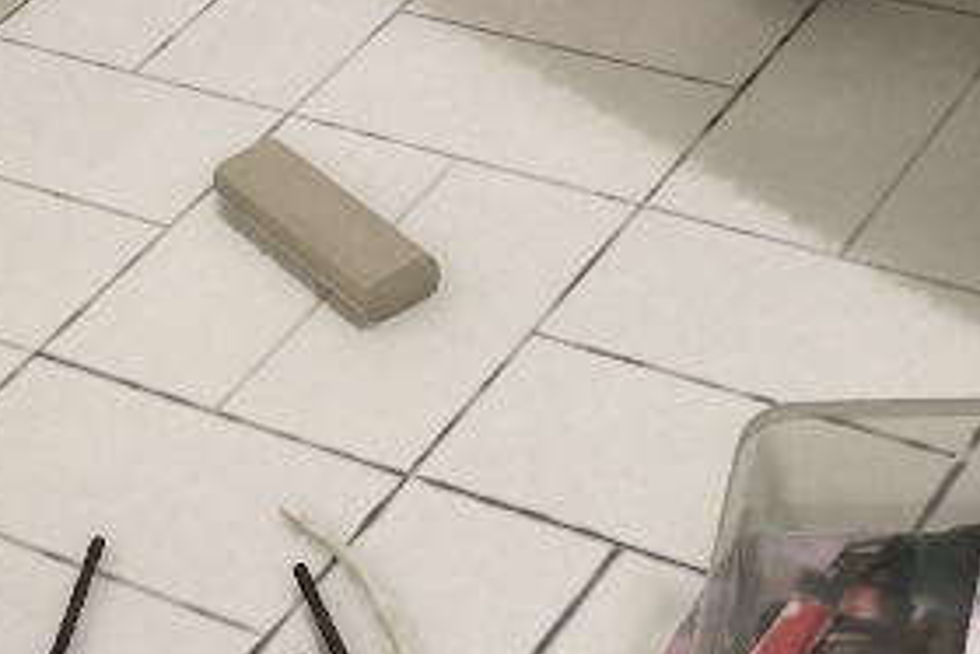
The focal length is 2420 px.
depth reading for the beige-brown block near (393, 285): 1.06 meters
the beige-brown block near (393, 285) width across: 0.04 meters
